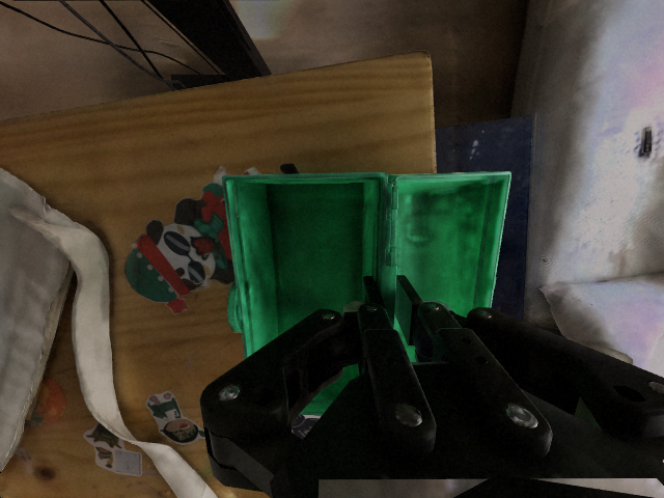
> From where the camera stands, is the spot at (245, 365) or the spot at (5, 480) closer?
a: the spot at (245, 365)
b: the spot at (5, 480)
a
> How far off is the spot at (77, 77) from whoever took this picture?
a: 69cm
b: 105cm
b
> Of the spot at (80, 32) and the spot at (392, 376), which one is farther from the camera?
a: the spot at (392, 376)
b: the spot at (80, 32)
b
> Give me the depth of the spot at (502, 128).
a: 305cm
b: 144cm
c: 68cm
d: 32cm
c
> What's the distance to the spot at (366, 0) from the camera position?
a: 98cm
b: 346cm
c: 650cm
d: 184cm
a
